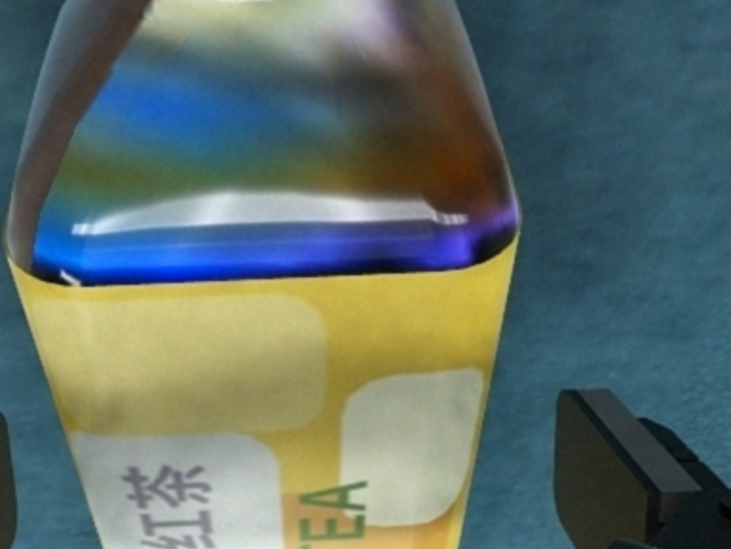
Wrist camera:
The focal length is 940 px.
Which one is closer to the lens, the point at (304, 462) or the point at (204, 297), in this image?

the point at (204, 297)

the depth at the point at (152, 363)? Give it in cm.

around 10.1 cm

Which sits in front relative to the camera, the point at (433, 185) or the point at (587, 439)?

the point at (433, 185)

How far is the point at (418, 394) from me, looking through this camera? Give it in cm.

around 10.8 cm

